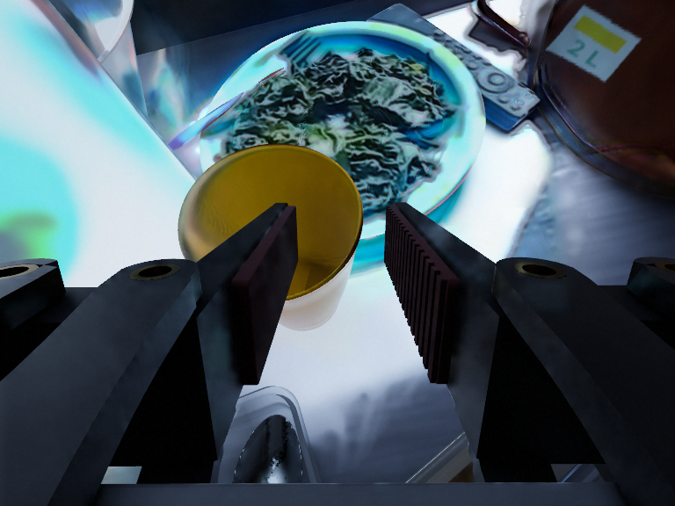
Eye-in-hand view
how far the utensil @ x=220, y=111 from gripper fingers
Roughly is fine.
0.24 m
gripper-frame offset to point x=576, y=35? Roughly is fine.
right by 0.17 m, up by 0.10 m, forward by 0.17 m
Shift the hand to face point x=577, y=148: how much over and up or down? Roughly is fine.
right by 0.18 m, up by 0.03 m
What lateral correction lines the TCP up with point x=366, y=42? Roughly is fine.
right by 0.03 m
